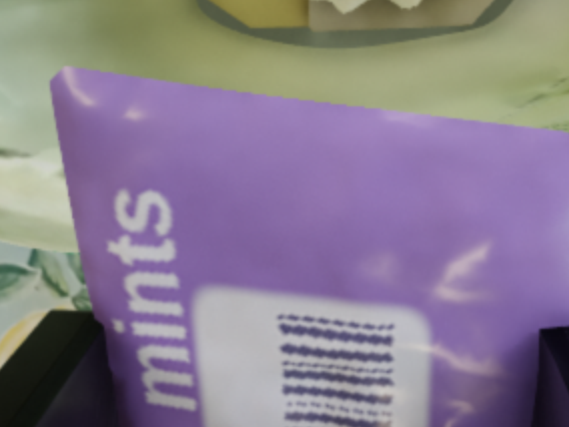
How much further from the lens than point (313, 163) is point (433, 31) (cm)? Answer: About 30.6 centimeters
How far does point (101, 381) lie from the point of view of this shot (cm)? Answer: About 7.6 centimeters
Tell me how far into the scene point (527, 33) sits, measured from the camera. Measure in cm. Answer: About 32.7 centimeters
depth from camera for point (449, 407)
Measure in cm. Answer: About 7.5 centimeters
